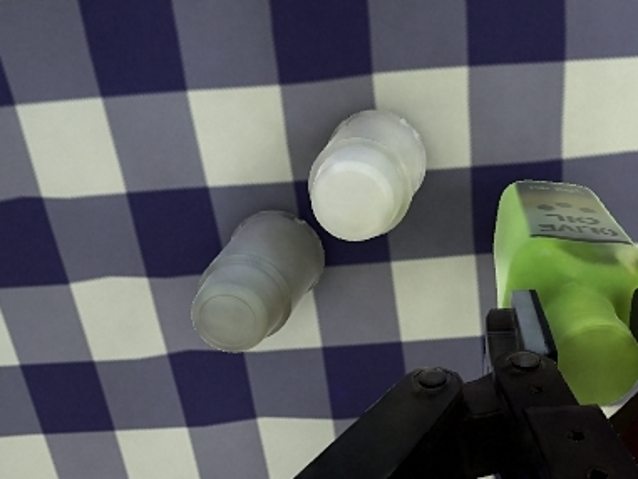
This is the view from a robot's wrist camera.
Tell me the distance between the white shaker at (382, 190) and the grey shaker at (257, 262).
A. 3.4 centimetres B. 1.7 centimetres C. 6.7 centimetres
C. 6.7 centimetres
How much is the distance from point (489, 213) to point (417, 287)?
A. 2.4 centimetres B. 5.1 centimetres
B. 5.1 centimetres
Tell me the distance from the camera to the grey shaker at (257, 262).
A. 46.2 centimetres B. 14.7 centimetres C. 26.0 centimetres D. 82.0 centimetres
C. 26.0 centimetres
I'd like to know how much farther point (417, 287) is than point (385, 183) from where the camera is.
A. 8.5 centimetres B. 4.4 centimetres C. 2.2 centimetres D. 1.1 centimetres
A. 8.5 centimetres
How much further from the lens than point (401, 406) is point (516, 128)?
A. 70.4 centimetres B. 33.8 centimetres C. 16.3 centimetres
C. 16.3 centimetres
Please determine whether the white shaker at (382, 190) is closer to the camera than point (97, 178).
A. No B. Yes
B. Yes
